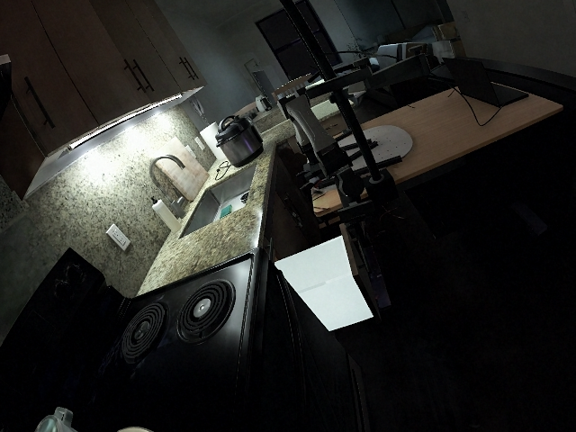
> Depth-wise, which is further back, the black oven @ (290, 349) or the laptop @ (481, 87)?
Farther: the laptop
> Is point (263, 156) or is point (310, 253) the farther one from the camera?
Point (263, 156) sits farther back.
> Point (229, 176) or point (238, 317): which one is nearer the camera?
That would be point (238, 317).
> depth from camera for point (252, 279)
Use centimetres.
Roughly 53.1 cm.
> Can you tell if point (174, 346) is closer to the camera than point (291, 409)?
No.
